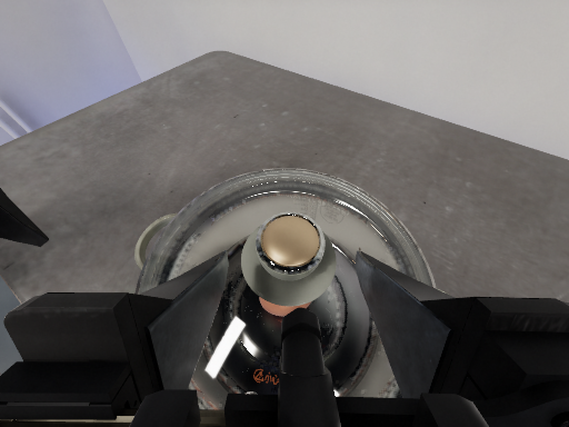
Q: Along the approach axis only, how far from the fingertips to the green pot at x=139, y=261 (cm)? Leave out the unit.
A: 6.4
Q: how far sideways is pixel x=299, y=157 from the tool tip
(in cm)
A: right: 2.5
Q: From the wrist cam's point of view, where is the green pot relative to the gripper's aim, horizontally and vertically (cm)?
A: left: 13.8; down: 4.3
